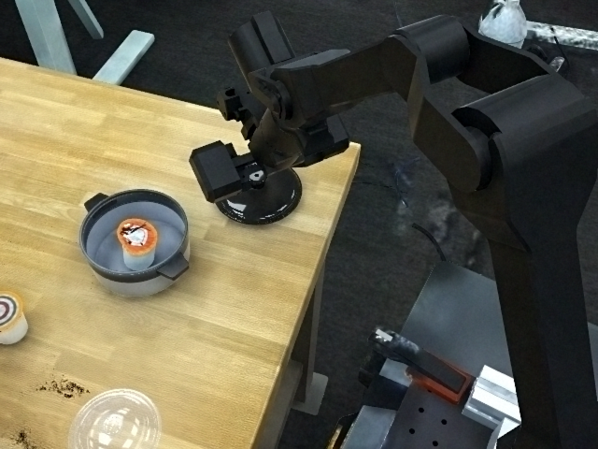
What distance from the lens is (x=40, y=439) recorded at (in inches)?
24.82

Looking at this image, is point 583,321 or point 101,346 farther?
point 101,346

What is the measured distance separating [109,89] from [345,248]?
85.6 cm

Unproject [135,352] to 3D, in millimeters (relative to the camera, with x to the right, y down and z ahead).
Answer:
(-182, 142, 692)

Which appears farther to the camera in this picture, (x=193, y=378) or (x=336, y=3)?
(x=336, y=3)

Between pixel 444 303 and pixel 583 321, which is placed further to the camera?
pixel 444 303

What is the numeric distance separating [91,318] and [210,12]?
1.822 m

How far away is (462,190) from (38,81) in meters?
0.822

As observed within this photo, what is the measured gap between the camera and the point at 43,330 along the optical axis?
0.705 m

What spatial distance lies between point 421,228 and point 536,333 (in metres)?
1.334

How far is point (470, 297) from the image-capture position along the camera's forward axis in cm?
73.6

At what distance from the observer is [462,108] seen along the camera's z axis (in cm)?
33.7

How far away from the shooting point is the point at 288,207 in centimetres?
81.3

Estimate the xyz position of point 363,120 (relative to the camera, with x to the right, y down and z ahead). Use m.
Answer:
(0.206, -0.331, 1.967)

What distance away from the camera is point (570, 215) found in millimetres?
355

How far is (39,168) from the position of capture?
2.809 ft

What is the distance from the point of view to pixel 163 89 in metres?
2.030
